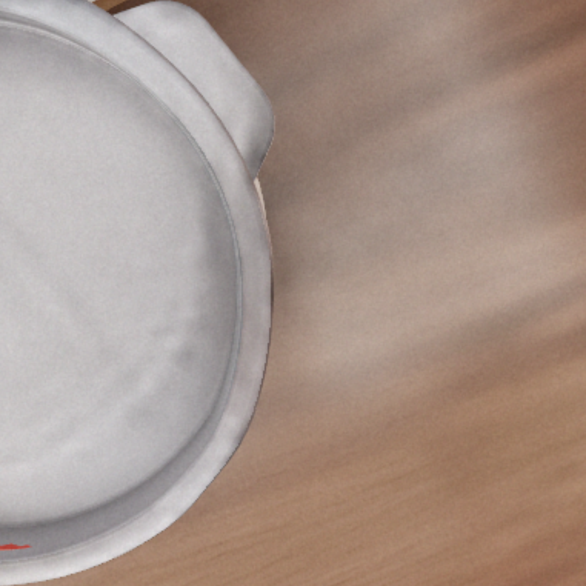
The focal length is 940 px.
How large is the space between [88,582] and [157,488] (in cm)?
7.1

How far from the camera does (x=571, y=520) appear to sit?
0.166 meters

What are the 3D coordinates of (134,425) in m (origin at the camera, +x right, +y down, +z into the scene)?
(-0.019, 0.016, 0.111)

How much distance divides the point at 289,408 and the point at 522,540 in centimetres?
4.9

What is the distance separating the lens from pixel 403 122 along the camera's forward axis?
15.3 centimetres

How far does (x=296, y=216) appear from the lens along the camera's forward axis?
15.6cm

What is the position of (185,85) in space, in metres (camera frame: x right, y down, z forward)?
(-0.011, -0.021, 0.095)

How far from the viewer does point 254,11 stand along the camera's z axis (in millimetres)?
150

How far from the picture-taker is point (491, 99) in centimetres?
15.3

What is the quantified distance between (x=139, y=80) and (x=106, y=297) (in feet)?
0.083

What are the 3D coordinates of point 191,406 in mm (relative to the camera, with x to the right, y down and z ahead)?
(-12, 13, 110)

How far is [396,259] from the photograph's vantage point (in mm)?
157

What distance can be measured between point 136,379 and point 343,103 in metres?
0.065

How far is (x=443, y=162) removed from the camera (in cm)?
15.5

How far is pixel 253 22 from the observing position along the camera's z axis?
15.0 centimetres

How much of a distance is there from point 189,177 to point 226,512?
80mm

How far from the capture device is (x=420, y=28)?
15.1cm
